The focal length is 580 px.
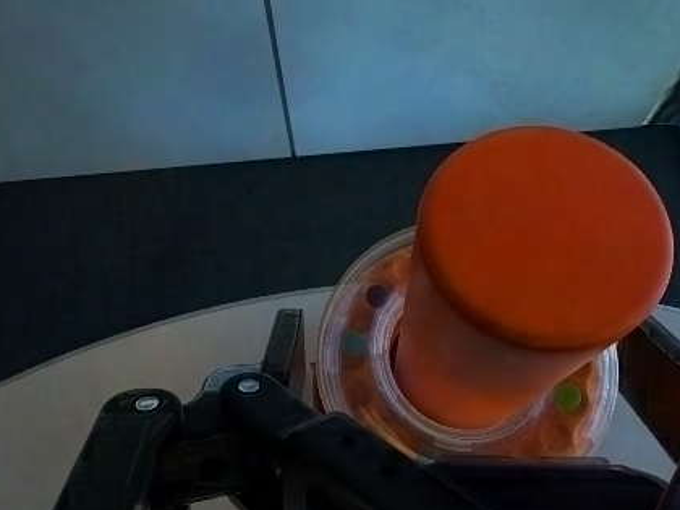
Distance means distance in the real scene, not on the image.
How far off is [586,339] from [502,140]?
0.036 metres

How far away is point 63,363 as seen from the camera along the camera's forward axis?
0.284 metres

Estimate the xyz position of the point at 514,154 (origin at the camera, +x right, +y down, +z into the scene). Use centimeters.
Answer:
(2.9, -1.6, 9.7)

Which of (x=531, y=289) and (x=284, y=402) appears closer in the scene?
(x=531, y=289)

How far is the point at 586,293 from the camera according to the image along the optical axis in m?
0.086

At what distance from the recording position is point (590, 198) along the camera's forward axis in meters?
0.092

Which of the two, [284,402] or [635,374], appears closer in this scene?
[284,402]

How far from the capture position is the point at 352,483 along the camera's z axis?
0.269 ft

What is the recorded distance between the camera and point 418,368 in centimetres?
13.1

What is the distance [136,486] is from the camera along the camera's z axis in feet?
0.288

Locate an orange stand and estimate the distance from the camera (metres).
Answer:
(539,258), 0.088 metres

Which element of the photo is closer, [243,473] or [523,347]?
[523,347]

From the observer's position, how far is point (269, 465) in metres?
0.116

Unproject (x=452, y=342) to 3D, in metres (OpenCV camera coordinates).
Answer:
(0.019, 0.015, 0.099)

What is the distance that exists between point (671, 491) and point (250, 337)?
22.7cm

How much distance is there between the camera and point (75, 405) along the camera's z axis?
10.81 inches

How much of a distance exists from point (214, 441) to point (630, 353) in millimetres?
109

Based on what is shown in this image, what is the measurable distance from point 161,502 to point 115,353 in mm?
192
